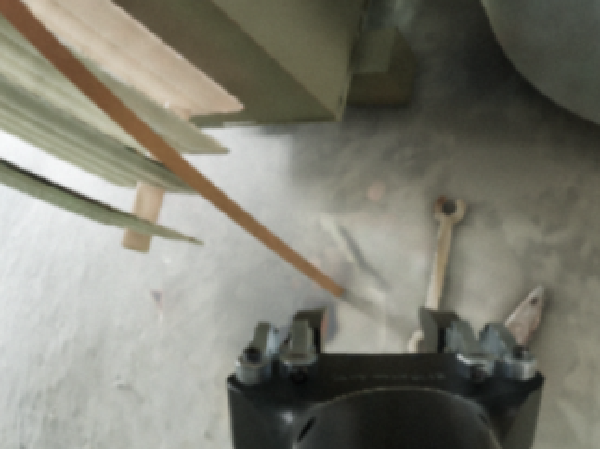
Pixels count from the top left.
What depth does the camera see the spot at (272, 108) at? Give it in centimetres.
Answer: I'd estimate 49.9 cm.
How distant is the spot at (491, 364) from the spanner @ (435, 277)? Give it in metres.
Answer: Approximately 0.344 m.
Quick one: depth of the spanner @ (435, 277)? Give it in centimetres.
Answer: That's 44.3 cm.
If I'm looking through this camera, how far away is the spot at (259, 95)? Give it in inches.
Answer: Somewhere near 18.6 in.
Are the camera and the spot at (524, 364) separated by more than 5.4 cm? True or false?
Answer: true
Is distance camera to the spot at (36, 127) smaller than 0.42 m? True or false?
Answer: true
